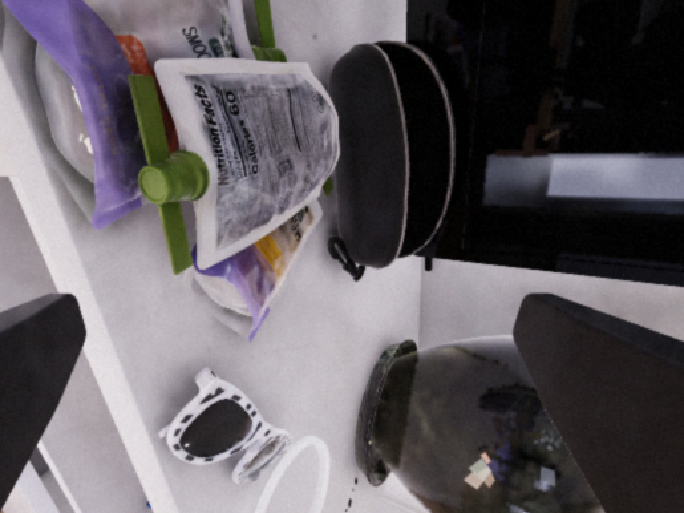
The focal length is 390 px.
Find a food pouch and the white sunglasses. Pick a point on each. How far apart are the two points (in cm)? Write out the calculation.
Food pouch: pixel (231, 174), depth ≈ 15.7 cm
White sunglasses: pixel (213, 427), depth ≈ 19.5 cm
Offset in the image plane ≈ 11.6 cm
Depth offset = 19.5 − 15.7 = 3.8 cm
Distance = √(offset in the image plane² + depth offset²) = √(11.6² + 3.8²) = 12.2 cm
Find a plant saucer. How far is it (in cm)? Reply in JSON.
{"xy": [376, 463], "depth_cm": 51.5}
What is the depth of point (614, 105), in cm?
24.5
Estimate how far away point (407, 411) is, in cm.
41.6
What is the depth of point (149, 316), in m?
0.180
